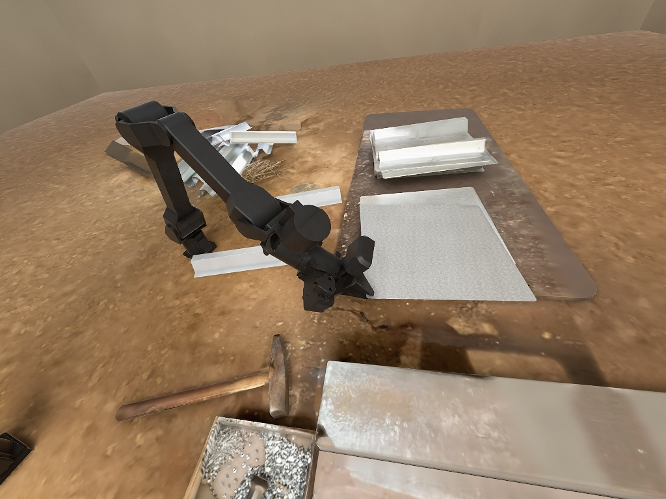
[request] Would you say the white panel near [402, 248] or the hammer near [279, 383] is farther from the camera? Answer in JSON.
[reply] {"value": "white panel"}
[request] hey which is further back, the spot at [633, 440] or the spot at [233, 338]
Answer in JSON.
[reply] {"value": "spot at [233, 338]"}
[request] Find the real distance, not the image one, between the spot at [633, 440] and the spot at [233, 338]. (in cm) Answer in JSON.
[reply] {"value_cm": 61.4}
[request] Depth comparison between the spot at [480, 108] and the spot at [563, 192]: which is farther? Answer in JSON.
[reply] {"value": "spot at [480, 108]"}
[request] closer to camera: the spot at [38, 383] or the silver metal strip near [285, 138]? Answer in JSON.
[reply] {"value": "spot at [38, 383]"}
